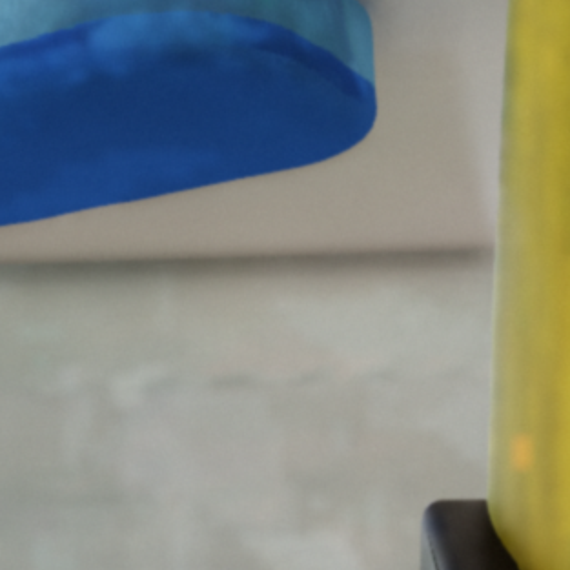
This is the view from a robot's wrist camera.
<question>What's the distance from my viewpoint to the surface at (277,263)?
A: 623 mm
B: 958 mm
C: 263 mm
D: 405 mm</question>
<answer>D</answer>
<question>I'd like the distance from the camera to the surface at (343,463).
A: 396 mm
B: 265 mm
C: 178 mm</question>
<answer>A</answer>
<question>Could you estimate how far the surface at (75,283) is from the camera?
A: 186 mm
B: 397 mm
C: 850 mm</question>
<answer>B</answer>
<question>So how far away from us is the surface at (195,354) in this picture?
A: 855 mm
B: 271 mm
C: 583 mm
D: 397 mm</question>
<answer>D</answer>
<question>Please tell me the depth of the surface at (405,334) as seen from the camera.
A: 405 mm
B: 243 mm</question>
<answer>A</answer>
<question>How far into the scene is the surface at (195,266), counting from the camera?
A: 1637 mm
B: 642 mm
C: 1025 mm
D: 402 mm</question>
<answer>D</answer>
